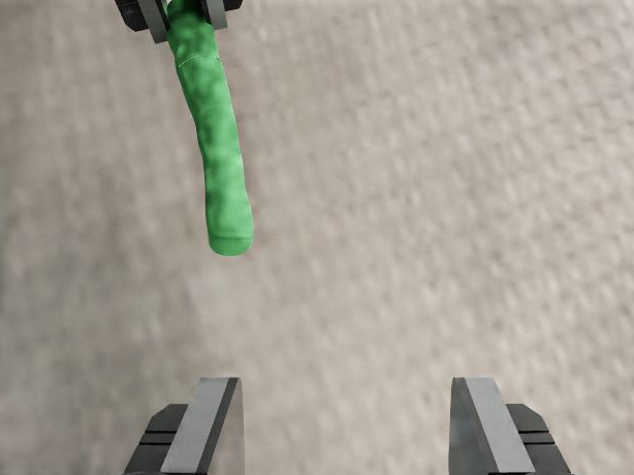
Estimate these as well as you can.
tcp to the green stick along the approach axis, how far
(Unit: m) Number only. 0.136
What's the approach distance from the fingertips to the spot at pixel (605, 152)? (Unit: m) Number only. 0.168
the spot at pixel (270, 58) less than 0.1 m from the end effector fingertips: Nope
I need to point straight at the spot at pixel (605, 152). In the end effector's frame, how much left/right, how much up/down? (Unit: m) right by 0.089 / up by 0.024
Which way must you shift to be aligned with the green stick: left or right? left
